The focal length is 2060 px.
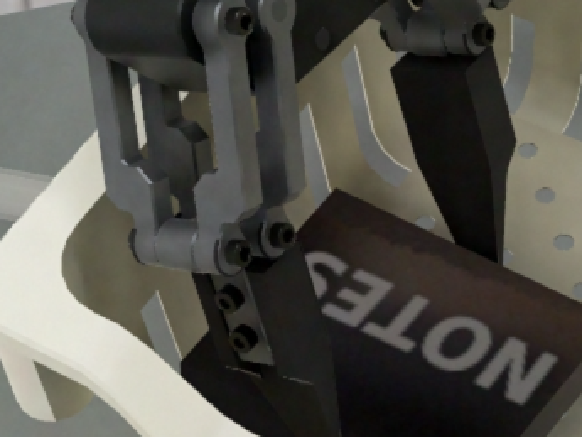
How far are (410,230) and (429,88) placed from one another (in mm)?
43

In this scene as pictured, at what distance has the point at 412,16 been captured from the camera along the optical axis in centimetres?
45.8

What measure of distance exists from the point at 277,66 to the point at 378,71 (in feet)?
0.437

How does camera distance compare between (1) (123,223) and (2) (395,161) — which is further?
(2) (395,161)

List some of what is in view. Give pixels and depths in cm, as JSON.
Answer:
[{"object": "black notebook", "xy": [463, 392], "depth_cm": 44.9}]

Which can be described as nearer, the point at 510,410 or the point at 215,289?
the point at 215,289

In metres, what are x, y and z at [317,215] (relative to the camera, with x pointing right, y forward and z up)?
(0.006, 0.493, 0.001)

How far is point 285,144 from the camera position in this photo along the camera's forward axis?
1.283 ft

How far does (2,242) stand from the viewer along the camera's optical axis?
1.400 feet

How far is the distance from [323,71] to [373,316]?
65 millimetres

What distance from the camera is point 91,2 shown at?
38.8 centimetres

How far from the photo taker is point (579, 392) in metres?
0.463

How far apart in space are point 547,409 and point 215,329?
0.078 metres

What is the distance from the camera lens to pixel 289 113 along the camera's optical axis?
0.391m

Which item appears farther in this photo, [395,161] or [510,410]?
[395,161]

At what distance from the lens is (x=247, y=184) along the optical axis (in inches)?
15.09

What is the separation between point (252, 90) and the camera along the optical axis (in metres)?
0.393

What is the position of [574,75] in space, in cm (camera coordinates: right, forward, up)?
(7.3, 52.9, 3.7)
